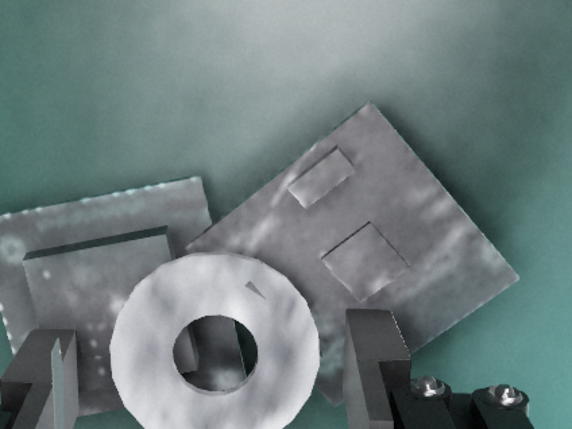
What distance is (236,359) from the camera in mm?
176

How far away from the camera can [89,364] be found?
0.558 ft

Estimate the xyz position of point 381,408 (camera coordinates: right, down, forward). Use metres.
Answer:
(0.012, 0.025, 0.136)

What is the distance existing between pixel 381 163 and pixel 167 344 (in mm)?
45

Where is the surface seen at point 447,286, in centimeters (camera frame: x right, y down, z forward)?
(2.6, 1.2, 16.6)

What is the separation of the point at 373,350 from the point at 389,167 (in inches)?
1.10

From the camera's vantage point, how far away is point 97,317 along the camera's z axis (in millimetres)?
167

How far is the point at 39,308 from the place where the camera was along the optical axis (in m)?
0.168

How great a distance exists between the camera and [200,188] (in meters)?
0.167

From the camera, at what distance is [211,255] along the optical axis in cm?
16.2

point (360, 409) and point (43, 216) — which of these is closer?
point (360, 409)

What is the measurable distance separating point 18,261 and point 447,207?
0.071 metres

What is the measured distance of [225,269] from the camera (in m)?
0.163

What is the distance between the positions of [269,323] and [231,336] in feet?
0.038

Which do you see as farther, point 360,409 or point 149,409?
point 149,409

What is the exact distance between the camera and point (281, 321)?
0.166 meters
